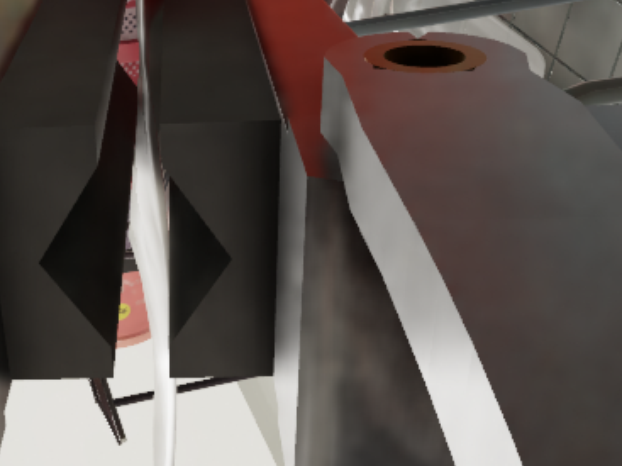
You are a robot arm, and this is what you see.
Input: In this picture, how far from the camera is the spot at (387, 436)?
[1] 3.1 centimeters
[2] 5.5 centimeters
Output: [2]
Input: Please determine whether the spot at (522, 21) is closer to the camera than the spot at (182, 243).
[1] Yes
[2] No
Output: [2]
Input: Looking at this photo, what's the depth of the spot at (609, 87)?
[1] 8.5 centimeters
[2] 13.1 centimeters
[3] 20.2 centimeters
Output: [3]
Input: distance from camera to the spot at (61, 104)?
[1] 12.5 centimeters
[2] 3.0 centimeters
[3] 1.5 centimeters
[4] 6.2 centimeters
Output: [4]
Input: i need the depth for the spot at (31, 314)
[1] 6.3 centimeters
[2] 10.4 centimeters
[3] 17.0 centimeters
[4] 27.8 centimeters
Output: [1]
Input: Camera-to-spot at (60, 299) range?
[1] 6.3 centimeters
[2] 10.8 centimeters
Output: [1]
